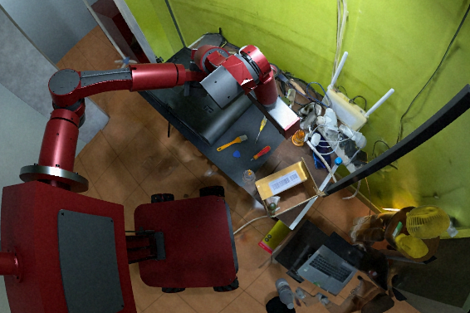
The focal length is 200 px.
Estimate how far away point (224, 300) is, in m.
1.16
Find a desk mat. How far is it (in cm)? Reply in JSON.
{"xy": [243, 128], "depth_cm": 85.0}
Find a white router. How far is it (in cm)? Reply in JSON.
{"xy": [355, 113], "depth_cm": 68.5}
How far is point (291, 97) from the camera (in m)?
0.84
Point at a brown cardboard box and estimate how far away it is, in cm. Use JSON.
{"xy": [289, 190], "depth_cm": 72.6}
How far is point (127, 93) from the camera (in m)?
1.99
